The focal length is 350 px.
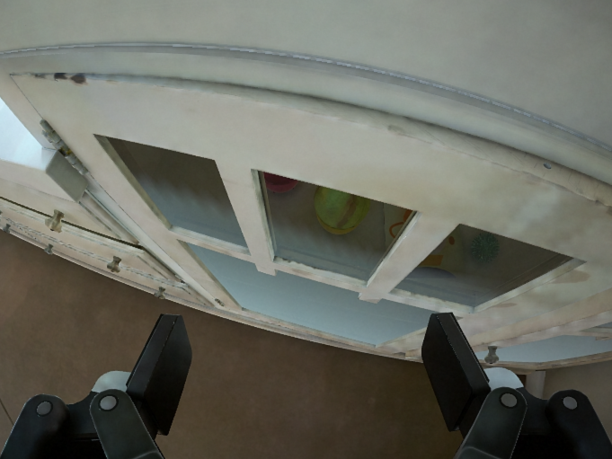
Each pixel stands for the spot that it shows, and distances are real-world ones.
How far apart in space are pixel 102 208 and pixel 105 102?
0.238 meters

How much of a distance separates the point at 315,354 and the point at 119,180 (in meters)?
0.876

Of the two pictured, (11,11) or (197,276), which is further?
(197,276)

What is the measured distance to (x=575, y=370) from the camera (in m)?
0.745

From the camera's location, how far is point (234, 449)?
0.897 meters

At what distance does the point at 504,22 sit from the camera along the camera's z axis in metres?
0.066

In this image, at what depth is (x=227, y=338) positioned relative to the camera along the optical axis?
103.6cm

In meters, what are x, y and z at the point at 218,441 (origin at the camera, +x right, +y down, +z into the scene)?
(-0.265, 0.655, 0.905)

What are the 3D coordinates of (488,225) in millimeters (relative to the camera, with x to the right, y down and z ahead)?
(107, -1, 184)

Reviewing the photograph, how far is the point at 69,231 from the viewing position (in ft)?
1.779

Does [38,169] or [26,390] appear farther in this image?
[26,390]

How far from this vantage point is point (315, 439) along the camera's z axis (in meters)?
0.916

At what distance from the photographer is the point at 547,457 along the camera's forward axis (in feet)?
0.217

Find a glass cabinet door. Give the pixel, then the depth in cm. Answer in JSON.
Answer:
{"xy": [449, 205], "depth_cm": 17.7}

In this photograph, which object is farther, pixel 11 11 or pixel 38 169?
pixel 38 169

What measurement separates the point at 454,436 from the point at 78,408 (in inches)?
46.27

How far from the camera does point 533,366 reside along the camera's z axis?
0.885m

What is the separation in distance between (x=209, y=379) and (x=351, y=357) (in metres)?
0.448
